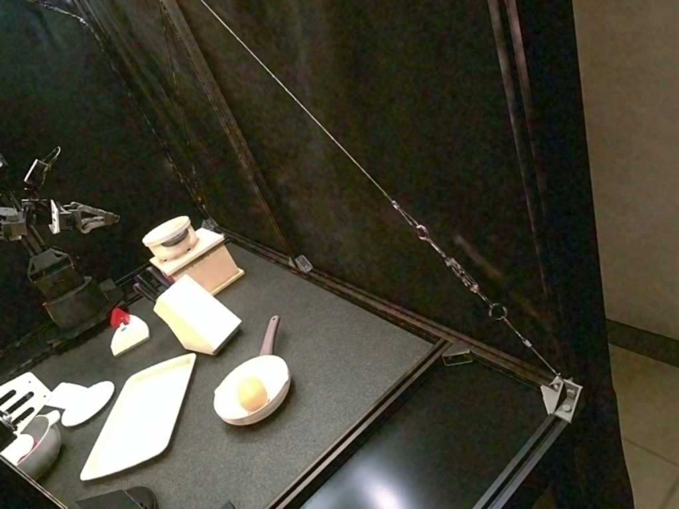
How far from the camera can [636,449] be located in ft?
3.648

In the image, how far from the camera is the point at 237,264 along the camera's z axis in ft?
3.637

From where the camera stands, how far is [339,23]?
1.408ft

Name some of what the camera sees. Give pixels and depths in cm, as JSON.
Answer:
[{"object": "cream pot", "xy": [161, 244], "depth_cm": 96.3}, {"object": "white knife block", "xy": [200, 329], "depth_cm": 77.5}, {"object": "toy iron", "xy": [124, 338], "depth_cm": 93.3}, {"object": "tray", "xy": [140, 411], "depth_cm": 73.3}, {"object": "cream plate", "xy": [87, 406], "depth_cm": 80.5}, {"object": "cream pan", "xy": [227, 405], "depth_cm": 65.2}]

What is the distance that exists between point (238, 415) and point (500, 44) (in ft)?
1.881

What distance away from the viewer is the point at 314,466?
0.500 meters

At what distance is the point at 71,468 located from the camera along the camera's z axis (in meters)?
0.681

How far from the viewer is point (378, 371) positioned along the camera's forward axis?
0.610 meters

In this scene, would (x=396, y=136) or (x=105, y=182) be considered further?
(x=105, y=182)

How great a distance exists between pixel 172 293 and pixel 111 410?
22.3 centimetres

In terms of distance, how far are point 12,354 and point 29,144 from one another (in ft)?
1.862

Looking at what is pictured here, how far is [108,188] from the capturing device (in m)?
1.234

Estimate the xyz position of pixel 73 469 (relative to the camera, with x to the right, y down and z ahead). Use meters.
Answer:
(-0.418, 0.338, 0.677)

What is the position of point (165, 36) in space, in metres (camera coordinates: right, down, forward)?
(-0.327, -0.410, 0.809)

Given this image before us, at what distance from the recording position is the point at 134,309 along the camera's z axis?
1.108 meters

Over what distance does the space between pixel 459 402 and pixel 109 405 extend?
633 mm

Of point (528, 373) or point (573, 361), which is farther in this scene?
point (528, 373)

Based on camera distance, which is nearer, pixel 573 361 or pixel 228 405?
pixel 573 361
